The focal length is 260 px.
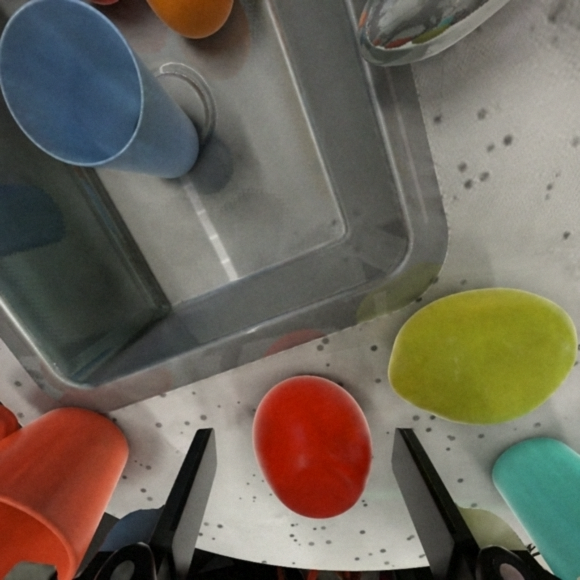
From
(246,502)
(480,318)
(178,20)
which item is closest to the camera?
(480,318)

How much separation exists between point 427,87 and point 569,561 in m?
0.169

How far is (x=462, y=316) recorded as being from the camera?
0.250 ft

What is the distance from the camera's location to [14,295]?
10.8 centimetres

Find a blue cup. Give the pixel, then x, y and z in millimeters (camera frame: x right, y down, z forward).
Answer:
[77,107], at (-93, -80, 112)

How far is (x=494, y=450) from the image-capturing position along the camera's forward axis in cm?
12.4

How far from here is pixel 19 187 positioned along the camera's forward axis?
0.401ft

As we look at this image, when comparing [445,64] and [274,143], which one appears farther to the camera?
[274,143]

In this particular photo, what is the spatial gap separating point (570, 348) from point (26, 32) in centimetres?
19.5

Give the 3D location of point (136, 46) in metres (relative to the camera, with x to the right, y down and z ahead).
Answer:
(-0.082, -0.130, 0.137)

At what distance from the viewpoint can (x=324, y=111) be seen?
12.3 cm

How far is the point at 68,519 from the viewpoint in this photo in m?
0.087

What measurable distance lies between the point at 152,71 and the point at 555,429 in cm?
27.2

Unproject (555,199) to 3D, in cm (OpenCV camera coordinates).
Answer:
(9.5, -3.3, 9.2)

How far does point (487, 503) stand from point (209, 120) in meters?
0.257

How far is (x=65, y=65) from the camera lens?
10.1 centimetres

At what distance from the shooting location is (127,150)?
9.2cm

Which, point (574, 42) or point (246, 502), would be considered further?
point (246, 502)

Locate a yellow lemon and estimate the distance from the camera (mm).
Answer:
(486, 353), 70 mm
